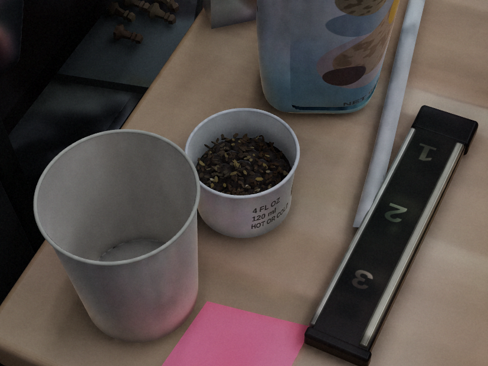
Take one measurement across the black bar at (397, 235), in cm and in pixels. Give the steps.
True span ≈ 4.4 cm
Edge pixels: (363, 219), (420, 246)
Apparent span = √((420 − 363)² + (246 − 219)²) = 63 px
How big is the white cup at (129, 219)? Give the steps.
True span ≈ 14.1 cm
Edge pixels: (82, 138), (187, 319)
Apparent span = √((187 − 82)² + (319 − 138)²) = 209 px
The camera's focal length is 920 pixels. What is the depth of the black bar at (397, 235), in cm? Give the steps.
Distance = focal length × true span / apparent span = 920 × 4.4 / 63 = 64.3 cm
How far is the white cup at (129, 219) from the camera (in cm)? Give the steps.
Distance = focal length × true span / apparent span = 920 × 14.1 / 209 = 62.1 cm
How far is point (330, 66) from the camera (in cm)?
65.9
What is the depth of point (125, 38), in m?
1.405
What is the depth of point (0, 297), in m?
1.182
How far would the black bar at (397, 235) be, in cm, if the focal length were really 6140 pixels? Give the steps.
Distance = focal length × true span / apparent span = 6140 × 4.4 / 63 = 428.8 cm
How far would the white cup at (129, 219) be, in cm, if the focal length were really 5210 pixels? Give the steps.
Distance = focal length × true span / apparent span = 5210 × 14.1 / 209 = 351.5 cm
